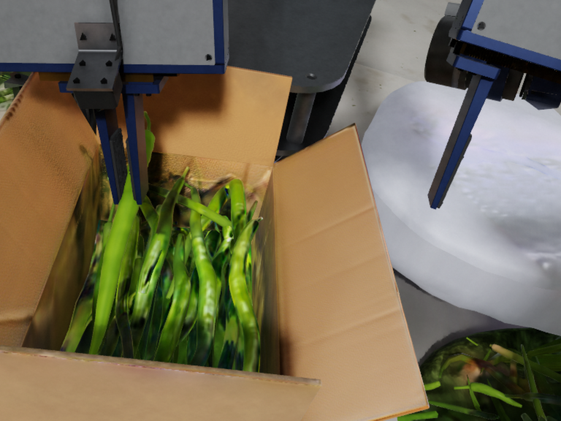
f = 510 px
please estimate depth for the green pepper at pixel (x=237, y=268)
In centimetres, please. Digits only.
44.9
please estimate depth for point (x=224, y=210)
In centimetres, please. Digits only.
57.6
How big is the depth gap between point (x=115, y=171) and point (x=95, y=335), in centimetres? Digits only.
5.4
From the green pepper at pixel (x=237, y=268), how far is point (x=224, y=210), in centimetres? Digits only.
13.9
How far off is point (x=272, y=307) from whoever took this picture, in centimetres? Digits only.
42.7
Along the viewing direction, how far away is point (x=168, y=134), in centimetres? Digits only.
50.8
